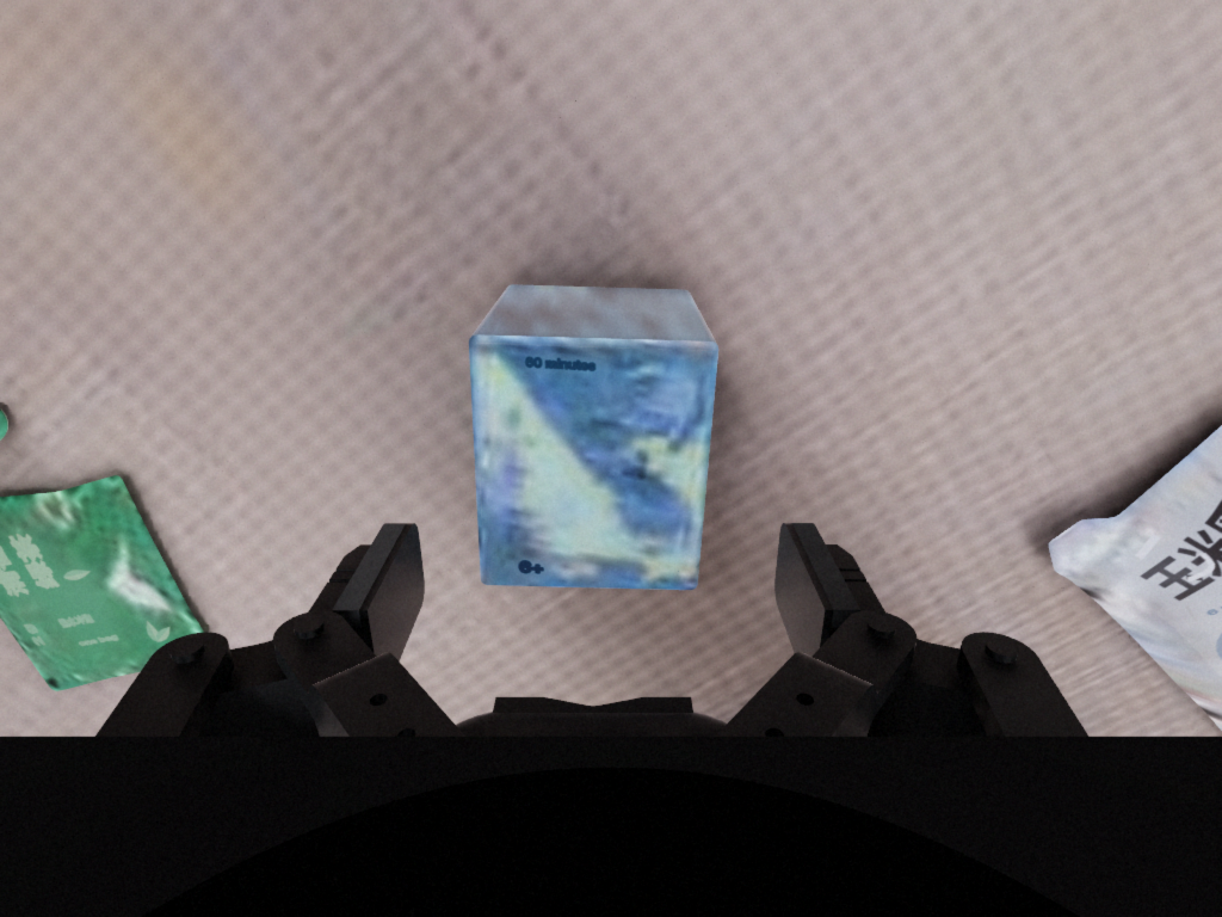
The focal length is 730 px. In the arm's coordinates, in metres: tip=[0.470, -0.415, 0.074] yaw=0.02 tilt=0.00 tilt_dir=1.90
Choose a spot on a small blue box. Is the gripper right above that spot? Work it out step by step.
Small blue box: pixel (613, 455)
Going straight down, the gripper lands at: (601, 479)
Offset right in the image: about 0.004 m
Offset up in the image: about 0.008 m
Image right, in the arm's axes = (cos(yaw), sin(yaw)) = (cos(0.02), sin(0.02)) = (1.000, 0.020)
Image up, in the arm's axes = (-sin(yaw), cos(yaw)) = (-0.020, 1.000)
Move = offset right * image right + offset up * image up = 0.004 * (1.000, 0.020) + 0.008 * (-0.020, 1.000) = (0.004, 0.008) m
Goal = tip + move = (0.470, -0.415) + (0.004, 0.008) = (0.474, -0.407) m
Length of the move = sqrt(0.004^2 + 0.008^2) = 0.009 m
Lined up (within 0.02 m)? 0.009 < 0.02, so yes
